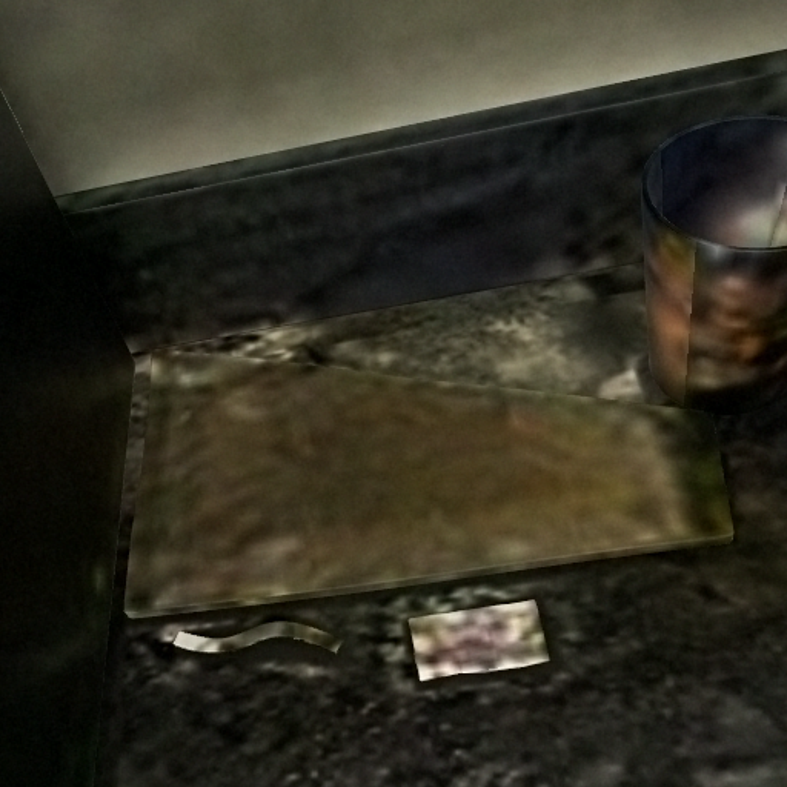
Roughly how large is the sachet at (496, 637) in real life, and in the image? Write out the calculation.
Actual span ≈ 5.6 cm
Opposite edges: (413, 650), (542, 631)
Span in pixels = √((542 − 413)² + (650 − 631)²) = 130 px
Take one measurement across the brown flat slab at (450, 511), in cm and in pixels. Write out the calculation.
Actual span ≈ 28.9 cm
Opposite edges: (138, 483), (733, 537)
Span in pixels = √((733 − 138)² + (537 − 483)²) = 597 px
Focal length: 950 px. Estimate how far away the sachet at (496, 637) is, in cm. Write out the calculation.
Distance from the camera = focal length × actual span ÷ span in pixels = 950 × 5.6 ÷ 130 = 40.9 cm
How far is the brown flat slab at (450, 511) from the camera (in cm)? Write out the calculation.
Distance from the camera = focal length × actual span ÷ span in pixels = 950 × 28.9 ÷ 597 = 46.0 cm
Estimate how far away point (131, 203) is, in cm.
48.4
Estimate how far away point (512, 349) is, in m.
0.513
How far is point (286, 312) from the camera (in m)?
0.546
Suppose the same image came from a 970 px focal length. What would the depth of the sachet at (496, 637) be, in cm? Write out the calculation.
Distance from the camera = focal length × actual span ÷ span in pixels = 970 × 5.6 ÷ 130 = 41.8 cm
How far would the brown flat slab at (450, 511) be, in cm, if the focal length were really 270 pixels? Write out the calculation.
Distance from the camera = focal length × actual span ÷ span in pixels = 270 × 28.9 ÷ 597 = 13.1 cm
